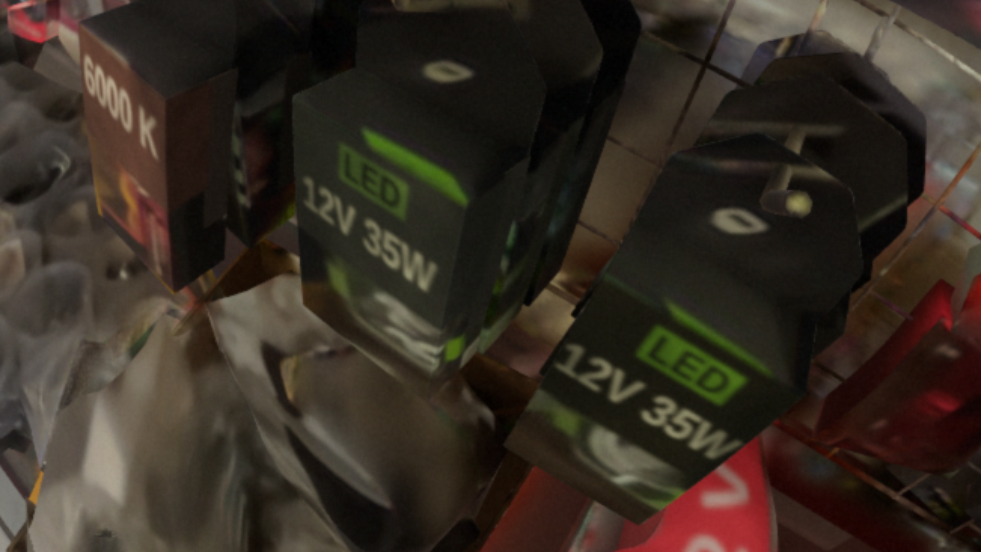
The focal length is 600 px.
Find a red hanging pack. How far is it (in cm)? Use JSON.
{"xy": [904, 389], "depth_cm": 19.2}
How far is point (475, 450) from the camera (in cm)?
26.6
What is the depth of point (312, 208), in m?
0.170
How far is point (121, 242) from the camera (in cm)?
38.0
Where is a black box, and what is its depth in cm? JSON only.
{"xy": [365, 189], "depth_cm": 14.9}
